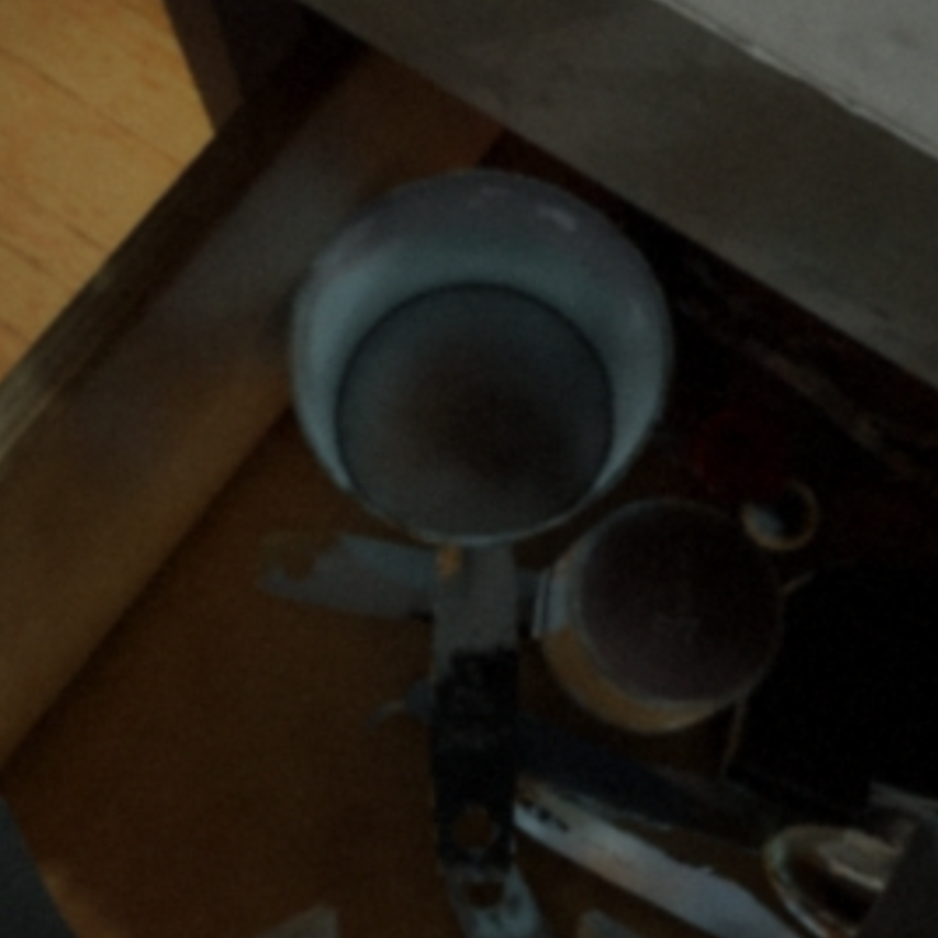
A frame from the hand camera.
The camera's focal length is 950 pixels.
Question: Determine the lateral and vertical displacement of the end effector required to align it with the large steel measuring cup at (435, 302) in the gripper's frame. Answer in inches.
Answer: 0.3 left; 2.4 up

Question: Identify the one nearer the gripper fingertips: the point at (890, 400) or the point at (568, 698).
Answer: point at (568, 698)

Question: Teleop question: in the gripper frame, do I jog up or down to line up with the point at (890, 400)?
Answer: up

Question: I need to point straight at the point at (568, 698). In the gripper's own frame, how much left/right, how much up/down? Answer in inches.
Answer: 1.0 right; 0.8 down

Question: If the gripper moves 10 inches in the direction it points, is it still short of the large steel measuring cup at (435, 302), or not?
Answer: no

